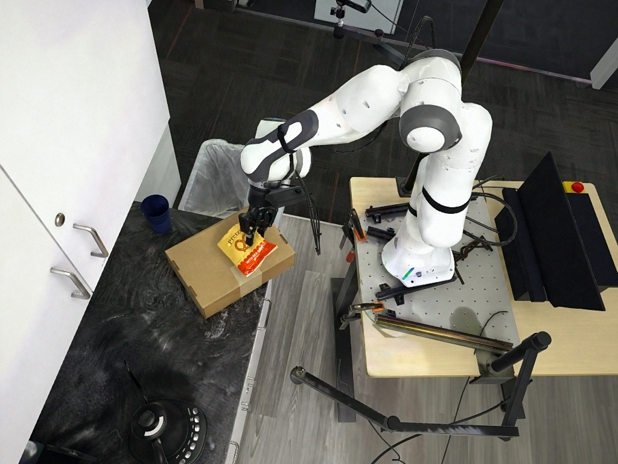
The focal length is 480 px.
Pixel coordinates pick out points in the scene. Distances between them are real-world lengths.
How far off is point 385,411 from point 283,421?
0.458 meters

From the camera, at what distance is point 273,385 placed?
2162mm

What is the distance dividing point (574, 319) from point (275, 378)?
1.253 metres

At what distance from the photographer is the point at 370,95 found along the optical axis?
2.955ft

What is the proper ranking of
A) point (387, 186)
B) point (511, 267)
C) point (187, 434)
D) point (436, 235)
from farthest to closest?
point (387, 186) → point (511, 267) → point (187, 434) → point (436, 235)

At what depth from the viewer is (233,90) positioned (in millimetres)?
3030

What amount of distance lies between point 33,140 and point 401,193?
1.229 metres

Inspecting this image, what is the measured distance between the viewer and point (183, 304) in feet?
4.628

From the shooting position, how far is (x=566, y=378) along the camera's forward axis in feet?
7.601

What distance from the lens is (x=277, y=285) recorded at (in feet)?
7.889

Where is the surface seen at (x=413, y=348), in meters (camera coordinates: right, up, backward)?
(0.302, -0.339, -1.399)

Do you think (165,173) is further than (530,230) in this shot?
Yes

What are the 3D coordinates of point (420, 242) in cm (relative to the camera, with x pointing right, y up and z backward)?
(29.7, -2.8, -127.7)

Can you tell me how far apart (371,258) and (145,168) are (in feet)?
2.466

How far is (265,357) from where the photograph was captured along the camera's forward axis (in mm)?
2219

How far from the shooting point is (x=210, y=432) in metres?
1.247

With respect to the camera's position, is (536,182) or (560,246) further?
(536,182)
